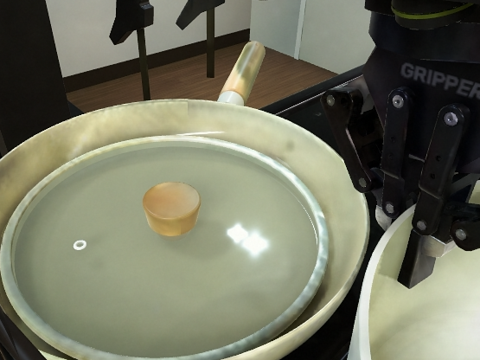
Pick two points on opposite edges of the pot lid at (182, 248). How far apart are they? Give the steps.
Real span ≈ 23.8 cm
Endpoints: (1, 248), (329, 248)
Span in the image = 329 - 1 = 328 px
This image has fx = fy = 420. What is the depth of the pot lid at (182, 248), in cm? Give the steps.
Depth = focal length * real span / span in the image = 420 * 23.8 / 328 = 30.5 cm
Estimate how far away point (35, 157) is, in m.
0.368
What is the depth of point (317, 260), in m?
0.304
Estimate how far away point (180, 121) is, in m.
0.437
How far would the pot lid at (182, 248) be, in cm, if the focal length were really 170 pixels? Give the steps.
Depth = focal length * real span / span in the image = 170 * 23.8 / 328 = 12.3 cm
